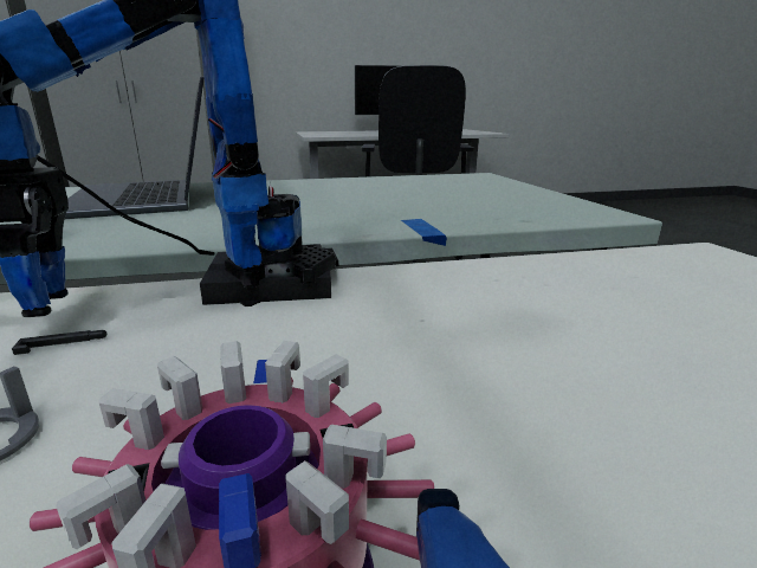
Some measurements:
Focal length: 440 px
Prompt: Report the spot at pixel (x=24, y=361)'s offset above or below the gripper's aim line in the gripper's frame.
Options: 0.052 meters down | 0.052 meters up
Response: 0.052 meters down

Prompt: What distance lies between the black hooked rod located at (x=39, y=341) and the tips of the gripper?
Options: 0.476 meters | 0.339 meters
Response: 0.339 meters

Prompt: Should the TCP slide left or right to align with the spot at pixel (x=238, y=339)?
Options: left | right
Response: left

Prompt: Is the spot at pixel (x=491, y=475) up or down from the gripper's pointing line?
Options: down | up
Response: down

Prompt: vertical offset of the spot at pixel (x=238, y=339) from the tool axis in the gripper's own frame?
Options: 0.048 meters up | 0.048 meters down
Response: 0.048 meters down

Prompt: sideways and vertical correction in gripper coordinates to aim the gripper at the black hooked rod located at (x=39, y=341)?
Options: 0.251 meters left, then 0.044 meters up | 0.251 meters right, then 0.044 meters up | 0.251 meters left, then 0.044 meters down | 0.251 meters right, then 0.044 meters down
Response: 0.251 meters left, then 0.044 meters down

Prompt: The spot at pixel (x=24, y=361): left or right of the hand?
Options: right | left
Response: left

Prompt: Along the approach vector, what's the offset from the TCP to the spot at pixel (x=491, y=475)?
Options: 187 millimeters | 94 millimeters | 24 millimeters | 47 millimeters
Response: 94 millimeters

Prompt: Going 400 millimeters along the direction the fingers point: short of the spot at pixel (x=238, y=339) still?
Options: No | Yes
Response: No

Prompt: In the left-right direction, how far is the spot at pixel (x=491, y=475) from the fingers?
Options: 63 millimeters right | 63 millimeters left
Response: 63 millimeters right

